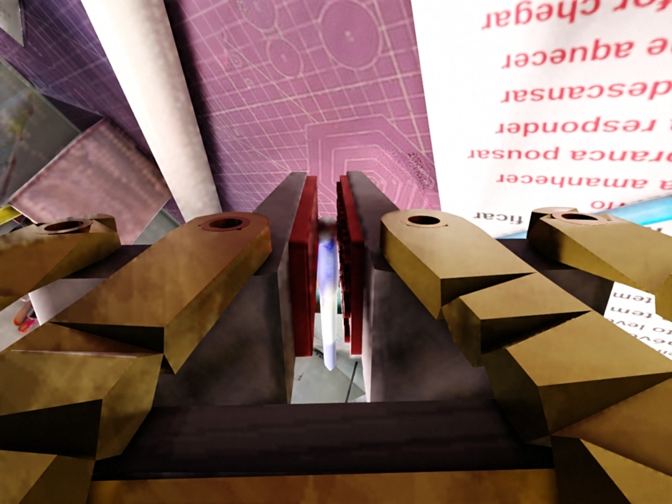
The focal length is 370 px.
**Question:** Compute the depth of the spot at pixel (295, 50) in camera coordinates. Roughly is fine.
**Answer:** 17cm.

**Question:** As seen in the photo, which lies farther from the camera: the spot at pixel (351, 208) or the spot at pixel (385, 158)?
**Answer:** The spot at pixel (385, 158).

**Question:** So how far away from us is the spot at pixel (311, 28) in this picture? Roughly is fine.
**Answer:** 16cm.

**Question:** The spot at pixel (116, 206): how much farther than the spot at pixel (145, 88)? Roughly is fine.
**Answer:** 11cm.

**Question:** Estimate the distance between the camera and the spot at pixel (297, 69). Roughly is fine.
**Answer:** 18cm.

